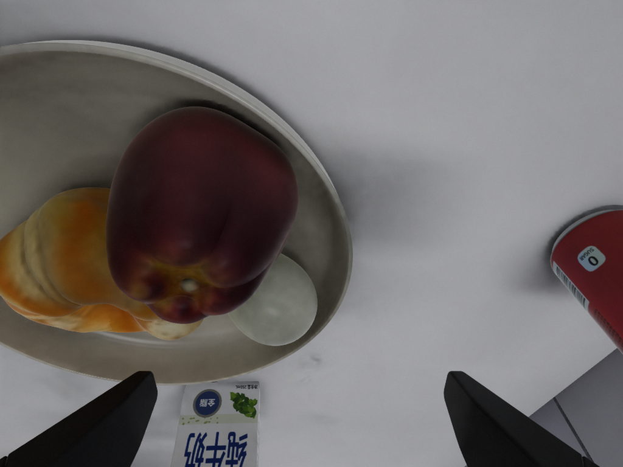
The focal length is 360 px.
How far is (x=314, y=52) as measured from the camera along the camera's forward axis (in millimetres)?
151

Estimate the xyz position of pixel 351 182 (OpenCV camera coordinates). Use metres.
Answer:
(0.021, -0.027, 0.192)

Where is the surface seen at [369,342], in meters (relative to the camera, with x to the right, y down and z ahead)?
(0.046, 0.087, 0.287)

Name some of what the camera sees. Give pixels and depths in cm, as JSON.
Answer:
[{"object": "dark red fruit", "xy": [163, 222], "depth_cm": 10.0}]

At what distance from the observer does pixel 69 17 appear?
13.7 cm

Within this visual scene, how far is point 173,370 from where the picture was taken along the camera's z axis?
9.71 inches

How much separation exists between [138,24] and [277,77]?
57 mm

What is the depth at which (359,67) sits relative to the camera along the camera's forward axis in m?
0.156

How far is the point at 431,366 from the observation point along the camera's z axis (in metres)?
0.317

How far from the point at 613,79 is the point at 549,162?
0.044 metres

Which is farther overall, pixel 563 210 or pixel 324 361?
pixel 324 361

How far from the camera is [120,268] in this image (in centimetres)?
10.8

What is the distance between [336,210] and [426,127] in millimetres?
60

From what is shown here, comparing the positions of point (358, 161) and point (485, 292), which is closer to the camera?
point (358, 161)

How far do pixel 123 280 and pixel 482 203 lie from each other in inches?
7.36

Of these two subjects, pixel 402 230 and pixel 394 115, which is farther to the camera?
pixel 402 230

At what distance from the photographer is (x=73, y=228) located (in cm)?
15.1

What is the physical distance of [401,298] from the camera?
0.256 meters
